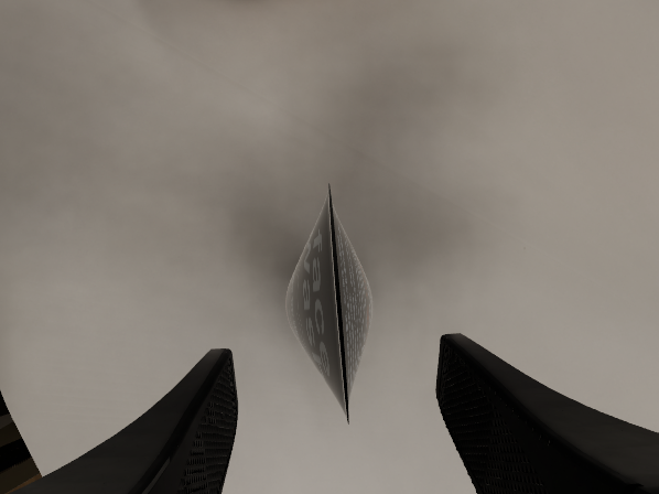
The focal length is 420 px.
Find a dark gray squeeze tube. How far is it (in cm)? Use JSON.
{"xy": [323, 302], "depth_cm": 14.9}
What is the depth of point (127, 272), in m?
0.261
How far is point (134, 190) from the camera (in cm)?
26.5
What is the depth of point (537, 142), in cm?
27.4
